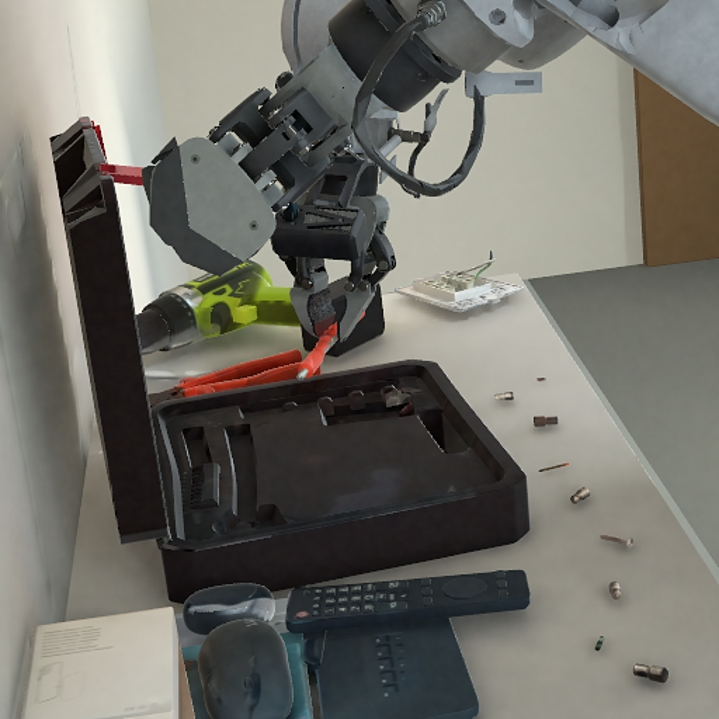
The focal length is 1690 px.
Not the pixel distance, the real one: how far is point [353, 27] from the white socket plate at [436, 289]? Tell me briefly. It comes to 98.0 cm.
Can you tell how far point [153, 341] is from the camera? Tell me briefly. Close to 166.3 cm.
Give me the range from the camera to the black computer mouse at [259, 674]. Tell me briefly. Close to 102.2 cm.
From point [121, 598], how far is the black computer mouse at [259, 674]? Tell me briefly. It comes to 22.2 cm.
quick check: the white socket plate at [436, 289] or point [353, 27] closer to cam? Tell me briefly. Point [353, 27] sits closer.
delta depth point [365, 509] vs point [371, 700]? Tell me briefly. Something like 17.5 cm.
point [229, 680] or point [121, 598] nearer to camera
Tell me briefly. Point [229, 680], I think.
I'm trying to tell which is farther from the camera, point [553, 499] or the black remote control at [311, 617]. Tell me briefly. Looks like point [553, 499].
